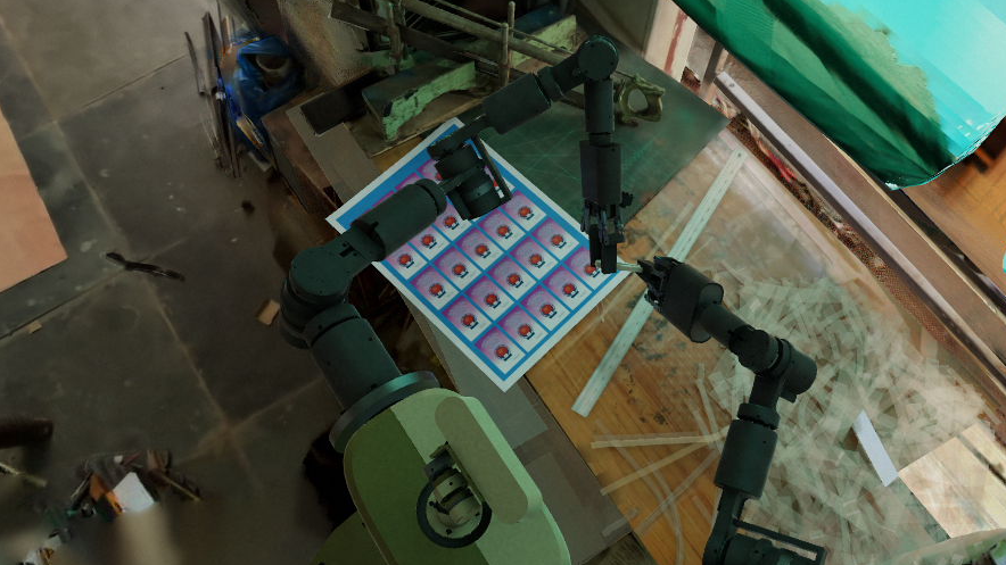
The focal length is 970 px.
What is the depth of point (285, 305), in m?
1.383
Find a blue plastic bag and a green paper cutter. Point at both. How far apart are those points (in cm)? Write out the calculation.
Blue plastic bag: at (260, 63), depth ≈ 264.3 cm
Green paper cutter: at (516, 41), depth ≈ 179.9 cm
Gap across the image ≈ 68.3 cm
Depth gap = 264.3 − 179.9 = 84.4 cm
Straight-line distance = √(gap across the image² + depth gap²) = √(68.3² + 84.4²) = 108.6 cm
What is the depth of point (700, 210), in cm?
186.1
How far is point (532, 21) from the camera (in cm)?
197.2
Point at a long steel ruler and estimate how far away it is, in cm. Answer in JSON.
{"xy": [643, 305], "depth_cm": 177.0}
